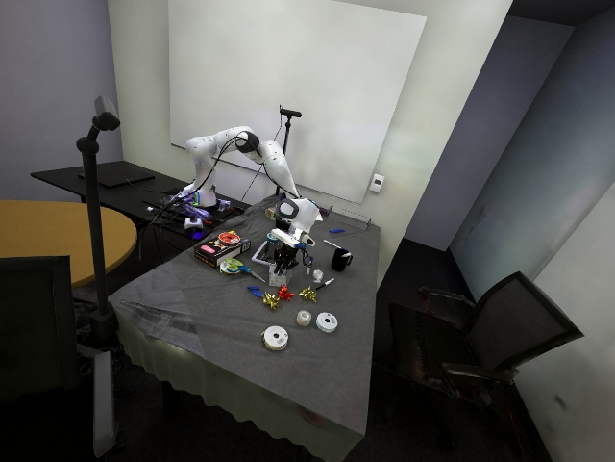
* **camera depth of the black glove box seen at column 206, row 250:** 3.6 ft
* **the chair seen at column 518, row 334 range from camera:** 3.8 ft
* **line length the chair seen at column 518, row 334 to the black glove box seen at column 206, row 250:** 5.0 ft
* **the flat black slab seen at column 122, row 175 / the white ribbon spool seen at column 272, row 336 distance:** 5.2 ft
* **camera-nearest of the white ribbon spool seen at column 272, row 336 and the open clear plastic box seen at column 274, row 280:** the white ribbon spool
